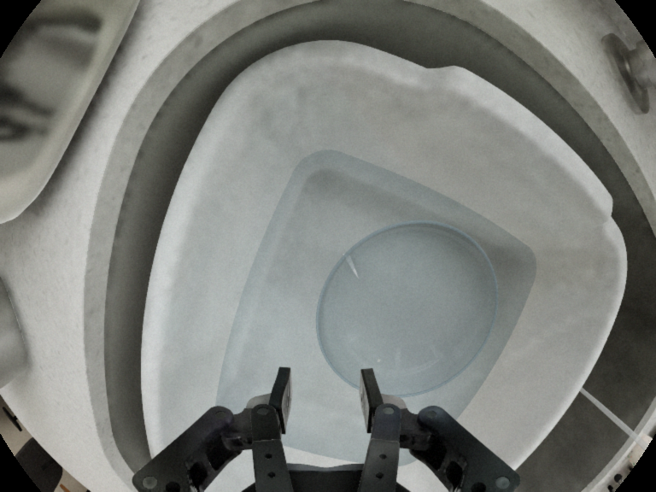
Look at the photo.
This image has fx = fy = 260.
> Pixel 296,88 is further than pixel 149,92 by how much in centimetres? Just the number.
3.8
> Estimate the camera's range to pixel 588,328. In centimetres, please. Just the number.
12.8
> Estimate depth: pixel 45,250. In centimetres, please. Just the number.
6.9
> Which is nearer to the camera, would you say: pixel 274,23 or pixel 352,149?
pixel 274,23
